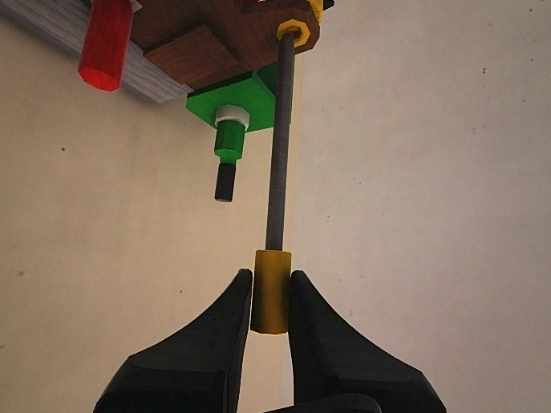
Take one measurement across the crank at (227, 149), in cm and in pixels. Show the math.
Actual size ≈ 6.7 cm
Endpoints: (221, 201), (232, 120)
Size in pixels = √((232 - 221)² + (201 - 120)²) = 82 px
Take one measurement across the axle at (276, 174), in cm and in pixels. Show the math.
Actual size ≈ 14.5 cm
Endpoints: (268, 335), (284, 33)
Size in pixels = √((284 - 268)² + (335 - 33)²) = 302 px
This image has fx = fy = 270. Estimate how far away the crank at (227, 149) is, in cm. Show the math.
Depth = focal length · actual size / size in pixels = 270 · 6.7 / 82 = 22.1 cm
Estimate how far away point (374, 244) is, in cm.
39.2
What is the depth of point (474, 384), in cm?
30.6
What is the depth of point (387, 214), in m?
0.39
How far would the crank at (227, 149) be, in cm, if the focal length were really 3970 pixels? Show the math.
Depth = focal length · actual size / size in pixels = 3970 · 6.7 / 82 = 324.4 cm
